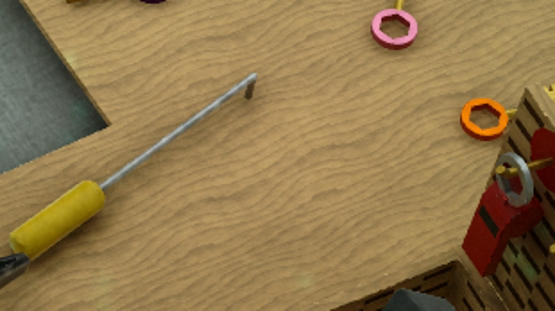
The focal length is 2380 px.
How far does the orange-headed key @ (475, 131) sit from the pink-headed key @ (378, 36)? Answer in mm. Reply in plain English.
The pink-headed key @ (378, 36) and the orange-headed key @ (475, 131) are 68 millimeters apart.
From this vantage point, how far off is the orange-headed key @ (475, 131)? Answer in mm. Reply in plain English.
The orange-headed key @ (475, 131) lies at roughly 1092 millimeters from the camera.
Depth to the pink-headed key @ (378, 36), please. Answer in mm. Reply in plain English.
From the lens, the pink-headed key @ (378, 36) is about 1120 millimeters away.
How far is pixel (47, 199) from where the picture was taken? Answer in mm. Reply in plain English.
In this image, the depth of pixel (47, 199) is roughly 1053 millimeters.
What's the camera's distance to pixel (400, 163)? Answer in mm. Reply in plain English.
The camera's distance to pixel (400, 163) comes out to 1083 millimeters.
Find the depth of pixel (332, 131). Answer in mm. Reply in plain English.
The photo places pixel (332, 131) at a depth of 1090 millimeters.
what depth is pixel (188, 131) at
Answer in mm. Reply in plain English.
The z-distance from the camera to pixel (188, 131) is 1083 millimeters.
